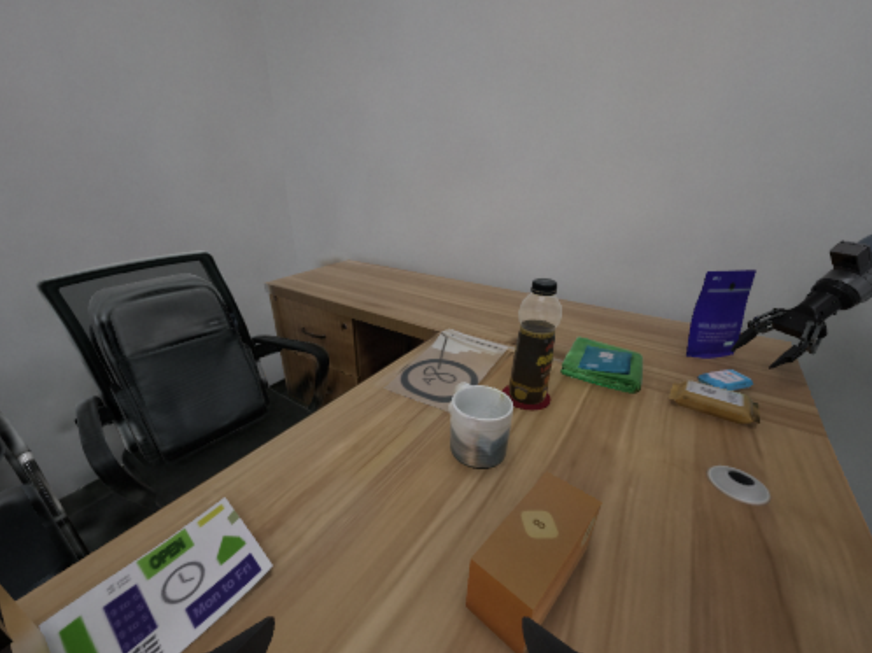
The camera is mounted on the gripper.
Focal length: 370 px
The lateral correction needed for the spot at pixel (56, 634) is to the left.
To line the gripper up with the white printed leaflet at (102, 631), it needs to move 301 mm to the left.
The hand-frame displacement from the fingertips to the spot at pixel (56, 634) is 343 mm to the left, 147 mm down and 246 mm forward.
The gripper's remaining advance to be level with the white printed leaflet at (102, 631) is 249 mm.
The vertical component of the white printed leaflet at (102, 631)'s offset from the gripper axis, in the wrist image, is 146 mm down.
